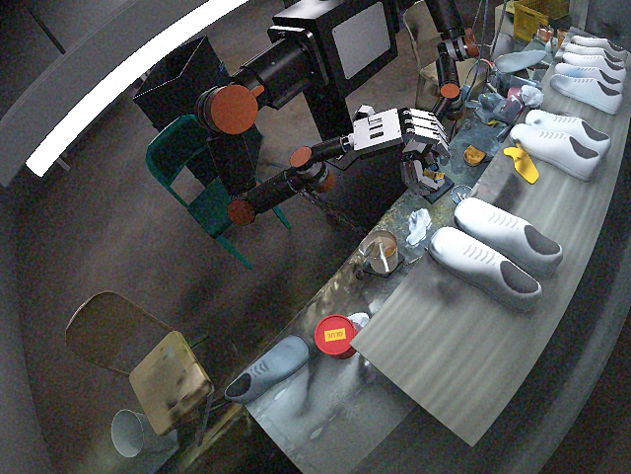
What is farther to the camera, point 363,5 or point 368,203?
point 368,203

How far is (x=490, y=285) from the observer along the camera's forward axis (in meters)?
0.595

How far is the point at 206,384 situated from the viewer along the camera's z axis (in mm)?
1132

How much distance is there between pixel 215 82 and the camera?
175.5cm

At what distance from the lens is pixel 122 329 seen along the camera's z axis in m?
1.141

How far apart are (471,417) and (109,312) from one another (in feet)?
4.138

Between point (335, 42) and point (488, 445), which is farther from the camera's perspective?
point (335, 42)

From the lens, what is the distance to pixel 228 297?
176.5cm

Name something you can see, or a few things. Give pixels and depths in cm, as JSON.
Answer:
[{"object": "teal chair", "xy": [186, 131], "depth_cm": 147.7}, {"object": "blue-grey shoe", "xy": [273, 373], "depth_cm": 82.5}]

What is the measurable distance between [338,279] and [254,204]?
330 mm

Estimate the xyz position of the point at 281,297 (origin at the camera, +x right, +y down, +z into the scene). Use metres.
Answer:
(-0.179, 0.319, 1.672)

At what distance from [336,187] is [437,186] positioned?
614 millimetres

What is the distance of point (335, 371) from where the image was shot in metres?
0.835

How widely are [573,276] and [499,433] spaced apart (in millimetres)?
425

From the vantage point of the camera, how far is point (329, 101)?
4.059 feet

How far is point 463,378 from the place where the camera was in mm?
560

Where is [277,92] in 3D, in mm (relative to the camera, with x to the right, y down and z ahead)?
(-99, -375, 779)

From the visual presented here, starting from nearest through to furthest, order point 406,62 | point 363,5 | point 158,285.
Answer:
point 363,5
point 158,285
point 406,62
